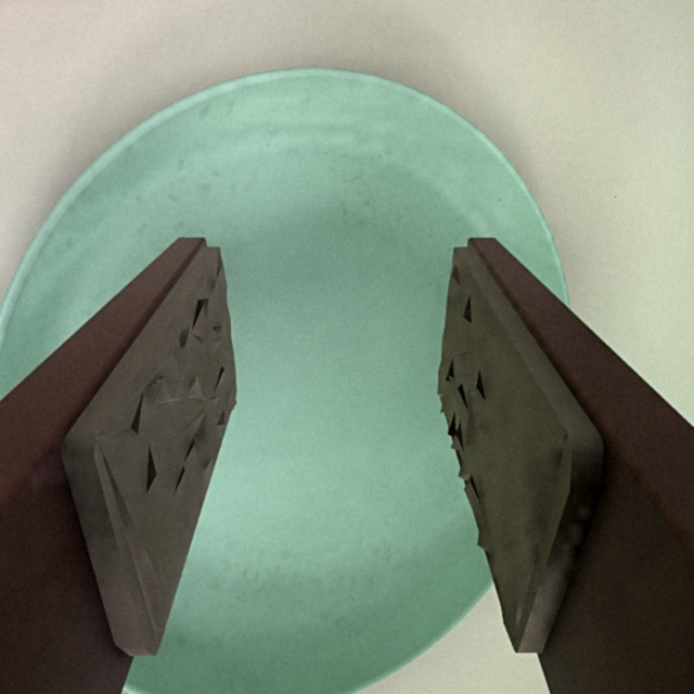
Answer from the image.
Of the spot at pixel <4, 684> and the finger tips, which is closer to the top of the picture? the finger tips
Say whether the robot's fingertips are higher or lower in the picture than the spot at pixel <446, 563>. higher
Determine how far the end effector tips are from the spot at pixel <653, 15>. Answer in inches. 10.7
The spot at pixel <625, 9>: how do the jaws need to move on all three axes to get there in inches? right: 5.0, up: 2.0, forward: 8.4
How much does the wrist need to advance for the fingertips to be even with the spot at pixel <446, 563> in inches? 3.0
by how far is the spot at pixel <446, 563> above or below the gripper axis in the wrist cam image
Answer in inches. down: 5.6
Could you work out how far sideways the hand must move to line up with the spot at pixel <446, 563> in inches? right: 1.6
